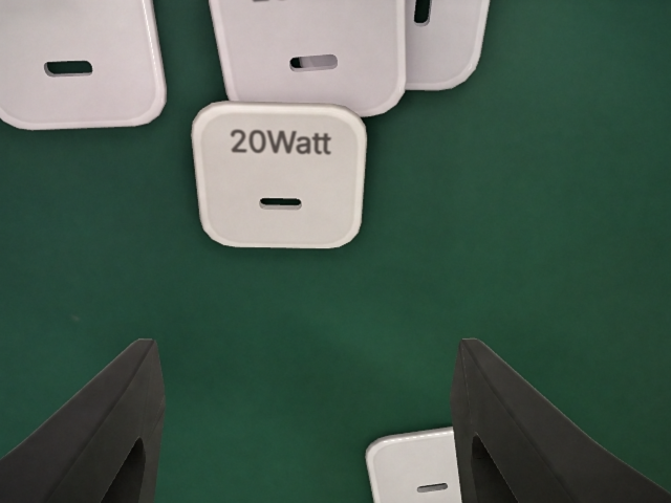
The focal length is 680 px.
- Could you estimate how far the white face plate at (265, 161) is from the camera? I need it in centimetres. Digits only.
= 12.6
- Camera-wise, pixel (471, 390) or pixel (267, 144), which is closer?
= pixel (471, 390)
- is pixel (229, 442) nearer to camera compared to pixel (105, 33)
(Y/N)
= N.
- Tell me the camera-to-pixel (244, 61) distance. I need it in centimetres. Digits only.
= 11.6
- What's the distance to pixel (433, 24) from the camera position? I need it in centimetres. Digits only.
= 11.5
